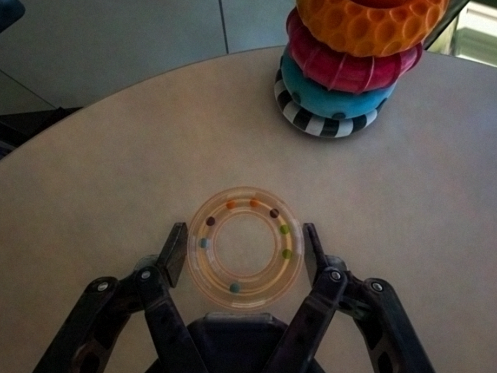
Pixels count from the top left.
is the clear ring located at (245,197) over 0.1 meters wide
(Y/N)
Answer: N
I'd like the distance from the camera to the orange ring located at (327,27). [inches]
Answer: 4.6 inches
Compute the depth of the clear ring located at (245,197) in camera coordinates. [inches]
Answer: 5.7 inches
